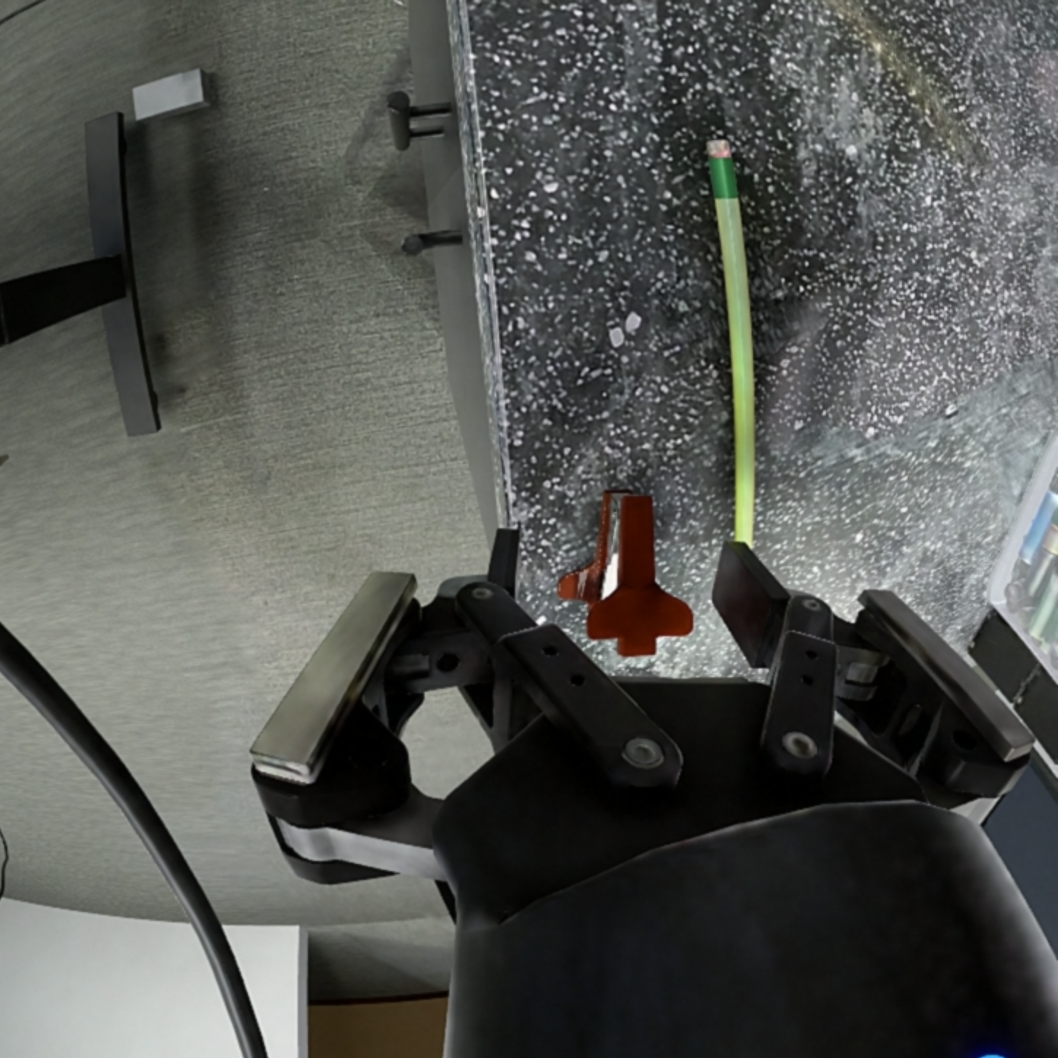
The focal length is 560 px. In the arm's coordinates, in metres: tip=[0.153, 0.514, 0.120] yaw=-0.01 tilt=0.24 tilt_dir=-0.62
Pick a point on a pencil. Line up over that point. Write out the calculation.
Pencil: pixel (721, 188)
Going straight down, the gripper lands at: (590, 506)
Gap right in the image ≈ 0.031 m
Gap up in the image ≈ 0.113 m
Image right, in the arm's axes = (cos(yaw), sin(yaw)) = (cos(-0.01), sin(-0.01)) = (1.000, -0.010)
Image up, in the arm's axes = (-sin(yaw), cos(yaw)) = (0.010, 1.000)
Move = gap right × image right + gap up × image up = 0.031 × (1.000, -0.010) + 0.113 × (0.010, 1.000) = (0.032, 0.113) m
Goal = tip + move = (0.153, 0.514) + (0.032, 0.113) = (0.185, 0.627) m
Length of the move = √(0.032² + 0.113²) = 0.117 m
Lined up already (within 0.02 m)? 0.117 ≥ 0.02, so no
